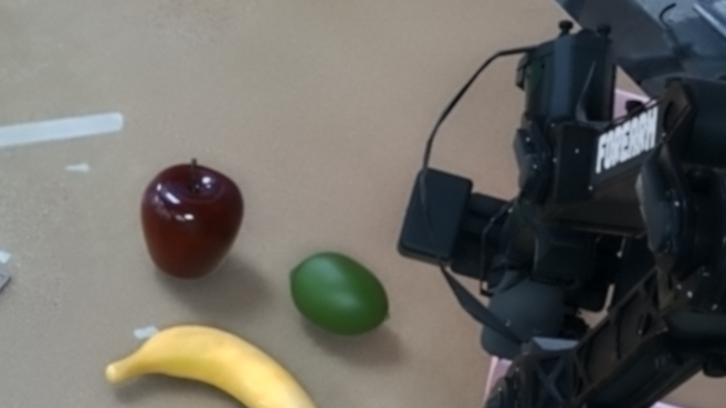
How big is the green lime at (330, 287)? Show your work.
True size ≈ 7.5 cm
Edges: (302, 259), (373, 330)
Size in pixels = √((373 - 302)² + (330 - 259)²) = 100 px
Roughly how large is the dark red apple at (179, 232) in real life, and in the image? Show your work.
True size ≈ 8.4 cm
Edges: (159, 269), (215, 170)
Size in pixels = √((215 - 159)² + (269 - 170)²) = 114 px
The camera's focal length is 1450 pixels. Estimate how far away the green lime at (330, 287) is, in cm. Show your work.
Distance from the camera = focal length · true size / size in pixels = 1450 · 7.5 / 100 = 108.8 cm
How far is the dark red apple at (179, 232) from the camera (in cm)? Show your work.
Distance from the camera = focal length · true size / size in pixels = 1450 · 8.4 / 114 = 106.8 cm
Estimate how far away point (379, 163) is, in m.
1.288
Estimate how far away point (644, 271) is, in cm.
97.3
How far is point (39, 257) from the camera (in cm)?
108.0
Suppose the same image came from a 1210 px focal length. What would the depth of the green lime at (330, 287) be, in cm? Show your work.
Distance from the camera = focal length · true size / size in pixels = 1210 · 7.5 / 100 = 90.8 cm
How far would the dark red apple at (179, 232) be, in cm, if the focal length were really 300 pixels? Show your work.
Distance from the camera = focal length · true size / size in pixels = 300 · 8.4 / 114 = 22.1 cm
